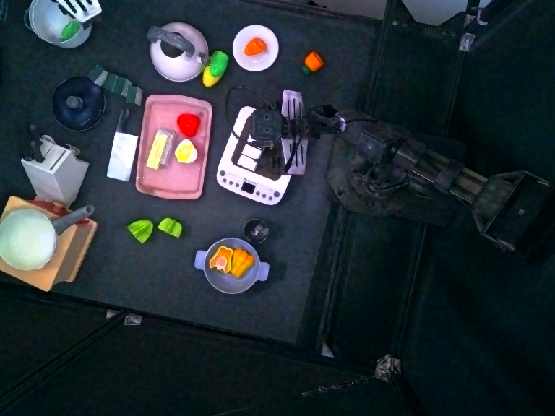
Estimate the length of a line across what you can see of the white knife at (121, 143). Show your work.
Actual span ~ 5.2 cm
Edge pixels: (113, 142), (136, 146)
Span in pixels = sqrt((136 - 113)**2 + (146 - 142)**2) = 23 px
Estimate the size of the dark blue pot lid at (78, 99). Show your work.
Actual span ~ 12.2 cm
Edge pixels: (78, 76), (78, 132)
Span in pixels = 132 - 76 = 56 px
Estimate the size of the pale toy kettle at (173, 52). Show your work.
Actual span ~ 12.1 cm
Edge pixels: (151, 57), (207, 46)
Span in pixels = sqrt((207 - 151)**2 + (57 - 46)**2) = 57 px
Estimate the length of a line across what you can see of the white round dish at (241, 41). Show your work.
Actual span ~ 10.1 cm
Edge pixels: (255, 24), (255, 71)
Span in pixels = 71 - 24 = 47 px
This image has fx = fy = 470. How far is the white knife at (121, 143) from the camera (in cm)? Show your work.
Depth = focal length * actual span / span in pixels = 470 * 5.2 / 23 = 106.3 cm
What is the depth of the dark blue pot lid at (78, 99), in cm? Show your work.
Depth = focal length * actual span / span in pixels = 470 * 12.2 / 56 = 102.4 cm
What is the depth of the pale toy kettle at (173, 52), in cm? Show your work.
Depth = focal length * actual span / span in pixels = 470 * 12.1 / 57 = 99.8 cm
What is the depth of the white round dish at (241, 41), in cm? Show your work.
Depth = focal length * actual span / span in pixels = 470 * 10.1 / 47 = 101.0 cm
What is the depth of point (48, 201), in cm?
104.1
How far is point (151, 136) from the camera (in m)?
1.04
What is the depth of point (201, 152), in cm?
103.5
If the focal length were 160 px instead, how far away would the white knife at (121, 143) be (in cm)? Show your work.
Depth = focal length * actual span / span in pixels = 160 * 5.2 / 23 = 36.2 cm
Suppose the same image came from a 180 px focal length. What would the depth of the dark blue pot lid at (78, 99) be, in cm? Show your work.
Depth = focal length * actual span / span in pixels = 180 * 12.2 / 56 = 39.2 cm
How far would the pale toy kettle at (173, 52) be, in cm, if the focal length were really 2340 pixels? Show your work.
Depth = focal length * actual span / span in pixels = 2340 * 12.1 / 57 = 496.7 cm
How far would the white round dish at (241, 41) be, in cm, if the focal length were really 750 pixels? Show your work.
Depth = focal length * actual span / span in pixels = 750 * 10.1 / 47 = 161.2 cm
